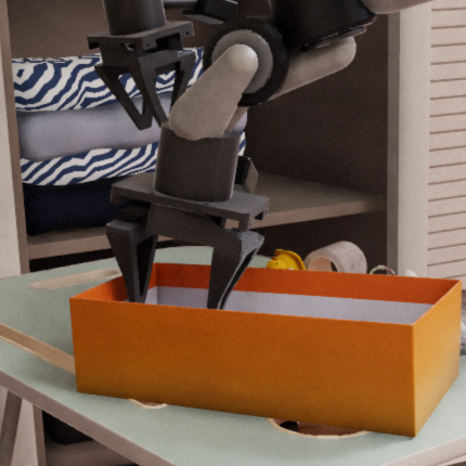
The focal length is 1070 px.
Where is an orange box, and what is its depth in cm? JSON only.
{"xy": [390, 357], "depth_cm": 65.2}
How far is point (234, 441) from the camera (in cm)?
67.1
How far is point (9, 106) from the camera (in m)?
1.408
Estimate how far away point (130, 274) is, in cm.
78.3
